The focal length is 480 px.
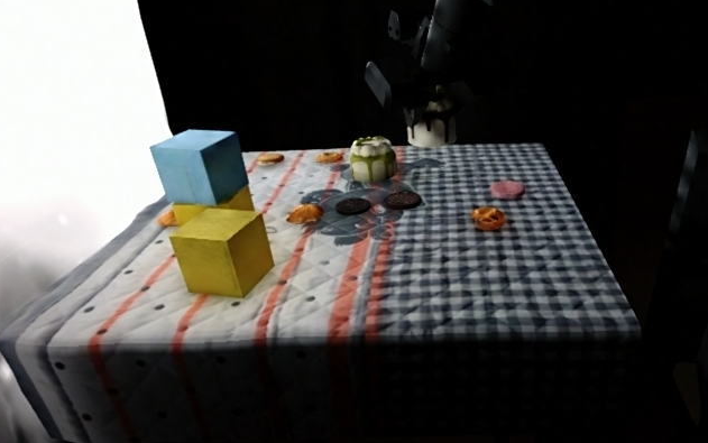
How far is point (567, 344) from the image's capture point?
0.37 meters

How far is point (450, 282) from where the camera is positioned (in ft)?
1.46

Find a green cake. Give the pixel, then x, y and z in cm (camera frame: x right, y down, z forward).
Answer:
[375, 155], at (3.4, -9.2, 68.4)

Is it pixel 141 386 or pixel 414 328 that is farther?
pixel 141 386

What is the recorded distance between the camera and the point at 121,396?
1.518 feet

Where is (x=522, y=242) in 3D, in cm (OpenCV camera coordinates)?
(18.3, 2.3, 49.4)

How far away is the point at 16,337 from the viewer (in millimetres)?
466

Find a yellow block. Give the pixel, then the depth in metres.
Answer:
[232,242], 0.452 metres

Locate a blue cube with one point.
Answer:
(213, 155)

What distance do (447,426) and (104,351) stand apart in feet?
1.00

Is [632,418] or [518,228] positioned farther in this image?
[632,418]

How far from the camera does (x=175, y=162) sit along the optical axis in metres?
0.52

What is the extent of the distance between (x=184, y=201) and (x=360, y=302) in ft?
0.75

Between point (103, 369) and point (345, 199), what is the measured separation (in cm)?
32.9

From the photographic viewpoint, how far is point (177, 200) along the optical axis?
21.45 inches

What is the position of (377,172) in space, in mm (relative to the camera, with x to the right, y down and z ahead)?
(37, -69, 689)

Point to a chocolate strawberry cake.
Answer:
(441, 129)

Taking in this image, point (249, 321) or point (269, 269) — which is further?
point (269, 269)

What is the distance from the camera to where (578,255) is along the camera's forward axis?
0.46m

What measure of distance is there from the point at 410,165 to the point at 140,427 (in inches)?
18.89

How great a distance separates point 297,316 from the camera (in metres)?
0.43
